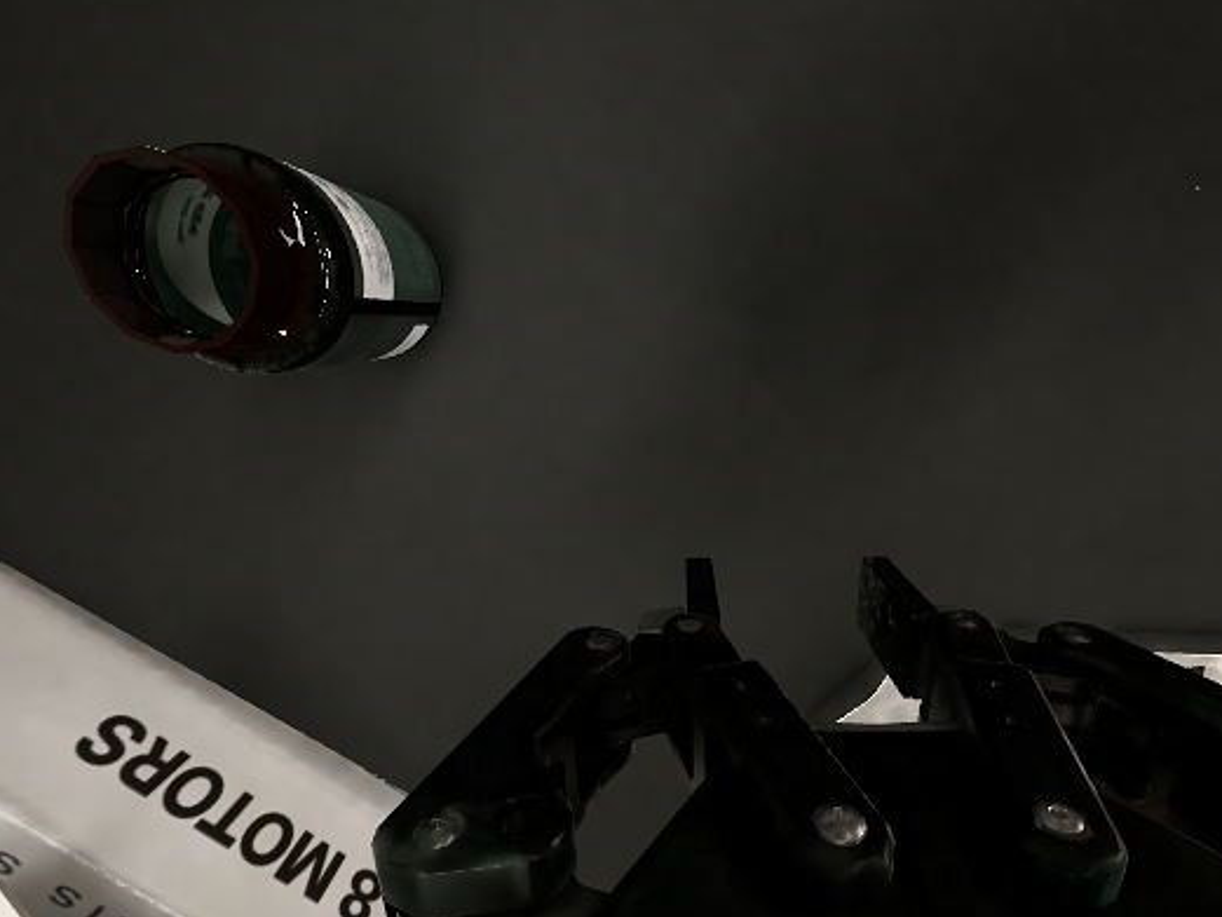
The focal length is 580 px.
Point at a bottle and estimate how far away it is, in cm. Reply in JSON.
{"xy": [209, 252], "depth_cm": 20.2}
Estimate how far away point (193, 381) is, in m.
0.268
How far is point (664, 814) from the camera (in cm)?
34.7
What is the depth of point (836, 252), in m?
0.249
